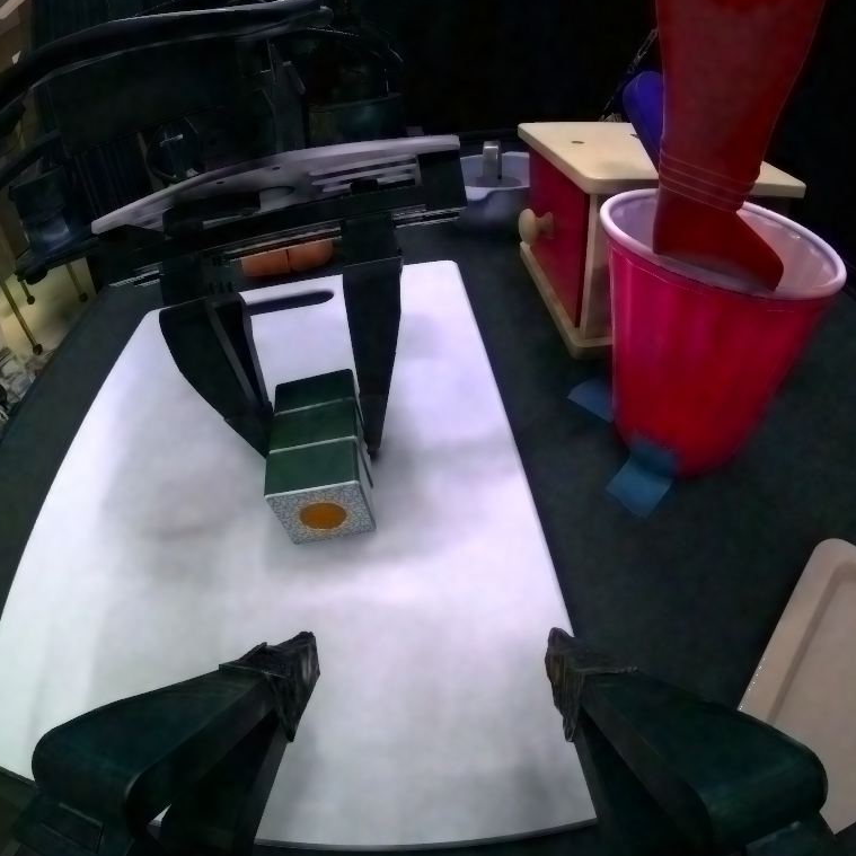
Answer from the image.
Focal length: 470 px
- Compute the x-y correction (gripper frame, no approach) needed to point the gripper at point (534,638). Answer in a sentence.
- The gripper should go 0.033 m to the right and 0.028 m down.
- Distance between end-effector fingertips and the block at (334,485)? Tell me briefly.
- approx 0.070 m
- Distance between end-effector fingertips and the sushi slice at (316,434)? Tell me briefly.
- approx 0.097 m
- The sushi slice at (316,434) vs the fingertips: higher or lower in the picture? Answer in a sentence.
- In the picture, the sushi slice at (316,434) appears higher than the fingertips.
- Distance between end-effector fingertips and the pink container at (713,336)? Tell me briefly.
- approx 0.124 m
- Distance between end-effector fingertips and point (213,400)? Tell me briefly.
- approx 0.123 m
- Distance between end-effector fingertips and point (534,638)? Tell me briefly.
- approx 0.054 m
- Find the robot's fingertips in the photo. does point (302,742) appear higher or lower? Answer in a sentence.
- In the photo, point (302,742) appears lower than the robot's fingertips.
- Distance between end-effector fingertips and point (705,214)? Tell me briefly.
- approx 0.128 m
